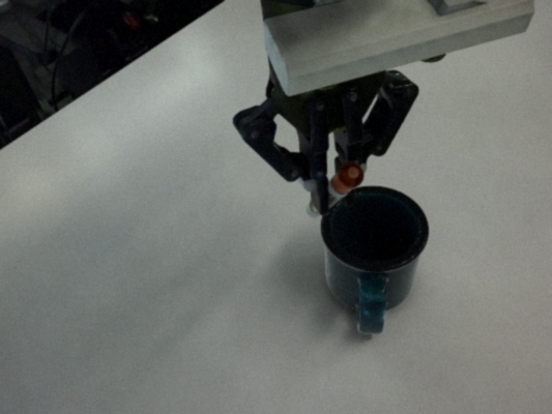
Q: Give the depth of the dark blue mug at pixel (379, 279) relative to the camera. Give it in cm.
A: ~50.9 cm
Q: Is it the case that the spot at (226, 250) lies farther from the camera than the spot at (252, 53)? (Y/N)
A: N
Q: What's the depth of the spot at (304, 82) in this frame in cm?
A: ~25.7 cm
Q: Tell me the distance from the viewpoint to the spot at (84, 117). Give it in cm.
A: ~82.2 cm
Q: Find out if the spot at (205, 246) is farther than 90 cm from the camera
(Y/N)
A: N
